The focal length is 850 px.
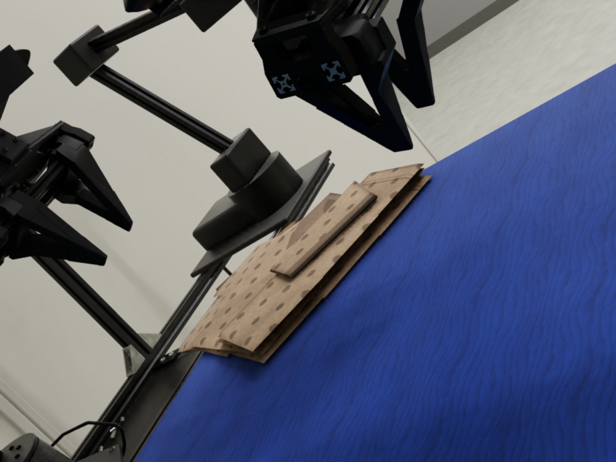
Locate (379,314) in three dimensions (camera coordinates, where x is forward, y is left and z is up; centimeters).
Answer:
(56.5, -4.7, -5.5)

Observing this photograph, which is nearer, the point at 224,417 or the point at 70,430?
the point at 224,417

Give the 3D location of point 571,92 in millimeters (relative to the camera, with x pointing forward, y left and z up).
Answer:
(641, -198, 105)

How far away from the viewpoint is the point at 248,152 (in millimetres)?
1274

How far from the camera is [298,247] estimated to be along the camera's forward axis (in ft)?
2.387

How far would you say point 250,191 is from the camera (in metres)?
1.252

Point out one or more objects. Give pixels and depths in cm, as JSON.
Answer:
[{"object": "spotted cloth", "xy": [240, 328], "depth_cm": 67.9}]

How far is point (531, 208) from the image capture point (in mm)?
534

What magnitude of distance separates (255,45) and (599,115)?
0.265 metres

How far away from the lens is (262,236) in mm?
1226

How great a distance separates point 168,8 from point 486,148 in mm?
643

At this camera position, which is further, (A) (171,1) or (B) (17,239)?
(B) (17,239)

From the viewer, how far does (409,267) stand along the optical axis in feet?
1.940

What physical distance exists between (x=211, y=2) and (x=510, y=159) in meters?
0.629

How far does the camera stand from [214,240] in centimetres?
133.4

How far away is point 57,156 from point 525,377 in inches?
19.96

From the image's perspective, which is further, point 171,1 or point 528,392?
point 171,1

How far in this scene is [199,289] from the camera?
1.286 meters
